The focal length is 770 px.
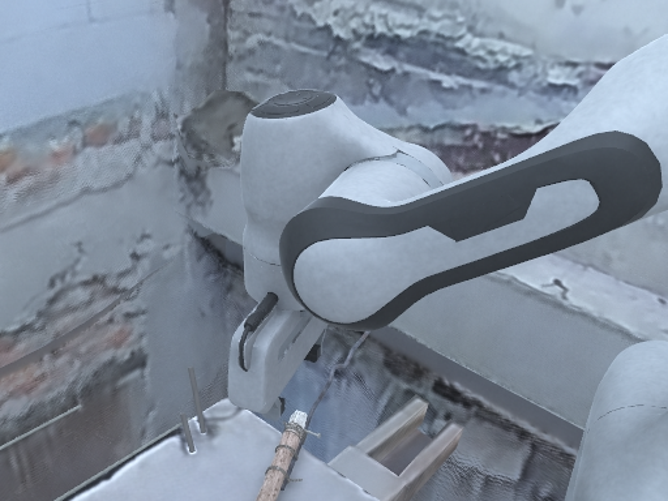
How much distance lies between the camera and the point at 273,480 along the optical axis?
3.285 ft

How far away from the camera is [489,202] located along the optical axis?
18.47 inches

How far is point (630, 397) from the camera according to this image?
628 millimetres

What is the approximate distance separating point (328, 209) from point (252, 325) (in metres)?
0.15

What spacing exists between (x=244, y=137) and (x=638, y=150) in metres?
0.30

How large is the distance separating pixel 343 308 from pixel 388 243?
0.06 metres

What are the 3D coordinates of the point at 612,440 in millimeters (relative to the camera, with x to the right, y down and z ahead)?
(215, 146, 591)

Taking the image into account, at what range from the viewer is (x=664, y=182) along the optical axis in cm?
45.3

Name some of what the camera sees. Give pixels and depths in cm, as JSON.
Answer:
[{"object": "brown wooden pole", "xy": [278, 469], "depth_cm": 101.6}]

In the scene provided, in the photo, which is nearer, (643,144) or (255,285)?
(643,144)

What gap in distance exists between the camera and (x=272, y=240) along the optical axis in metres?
0.63

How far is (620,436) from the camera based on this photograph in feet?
1.93

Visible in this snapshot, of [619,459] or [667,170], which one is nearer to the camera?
[667,170]

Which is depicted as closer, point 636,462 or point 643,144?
point 643,144

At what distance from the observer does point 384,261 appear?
19.71 inches

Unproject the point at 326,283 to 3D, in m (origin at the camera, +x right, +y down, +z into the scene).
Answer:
(-0.005, 0.022, 0.514)

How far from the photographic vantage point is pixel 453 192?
18.84 inches

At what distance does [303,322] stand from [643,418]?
295 mm
